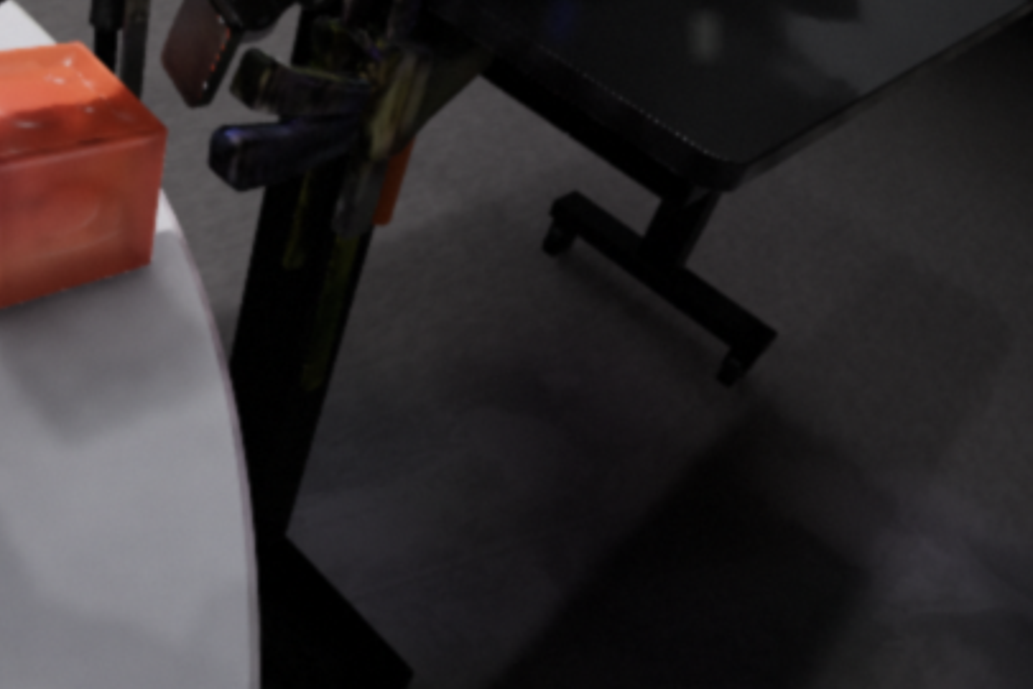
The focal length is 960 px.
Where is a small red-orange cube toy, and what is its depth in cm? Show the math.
Location: (59, 195)
Edge pixels: (22, 48), (49, 292)
Span in pixels = √((49 − 22)² + (292 − 48)²) = 245 px
Physical span ≈ 7.4 cm
Distance from the camera = focal length × physical span ÷ span in pixels = 960 × 7.4 ÷ 245 = 29.0 cm
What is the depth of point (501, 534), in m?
1.17
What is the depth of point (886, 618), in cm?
123.6
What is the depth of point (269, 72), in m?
0.41
